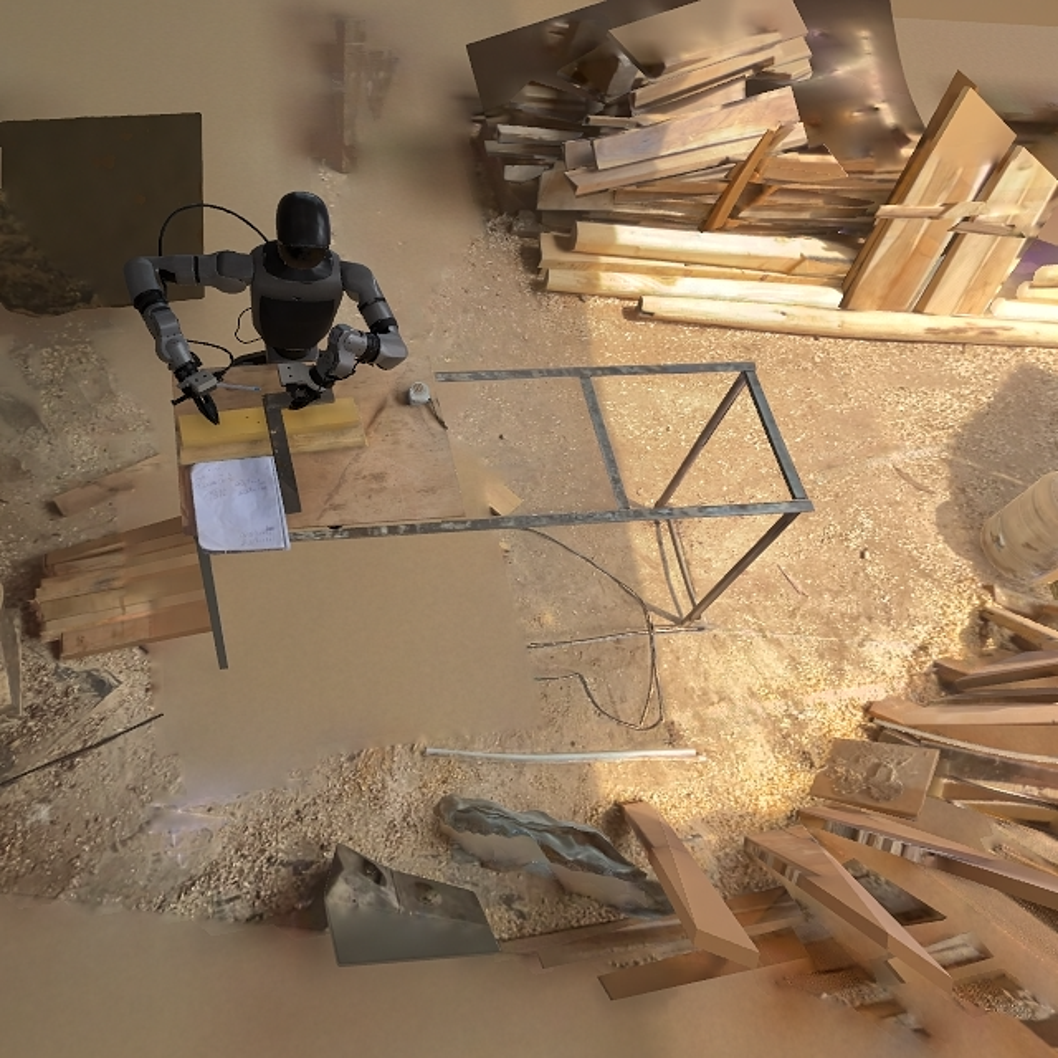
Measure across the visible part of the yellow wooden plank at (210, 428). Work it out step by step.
True size ≈ 18.2 cm
Opposite edges: (180, 432), (265, 422)
Size in the image = √((265 - 180)² + (432 - 422)²) = 86 px
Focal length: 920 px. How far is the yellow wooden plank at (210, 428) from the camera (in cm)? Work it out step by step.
Distance from the camera = focal length × true size / size in the image = 920 × 18.2 / 86 = 194.7 cm
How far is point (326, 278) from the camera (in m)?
2.07
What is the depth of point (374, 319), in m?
2.08
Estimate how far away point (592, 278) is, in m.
3.60
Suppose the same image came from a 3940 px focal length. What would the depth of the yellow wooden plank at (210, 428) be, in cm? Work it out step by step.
Distance from the camera = focal length × true size / size in the image = 3940 × 18.2 / 86 = 833.8 cm
